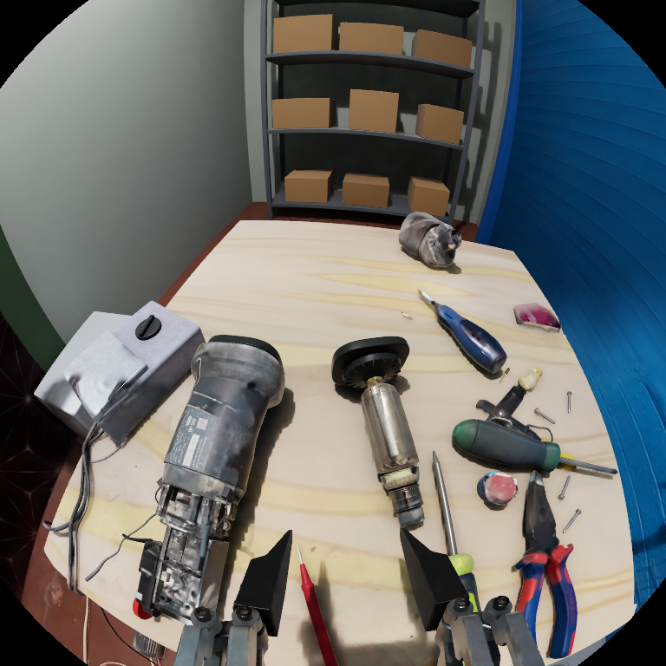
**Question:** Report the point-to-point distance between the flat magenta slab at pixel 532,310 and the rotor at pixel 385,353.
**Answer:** Roughly 0.302m.

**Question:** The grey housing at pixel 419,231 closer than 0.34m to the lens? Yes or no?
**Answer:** No.

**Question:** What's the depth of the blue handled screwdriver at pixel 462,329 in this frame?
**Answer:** Roughly 0.309m.

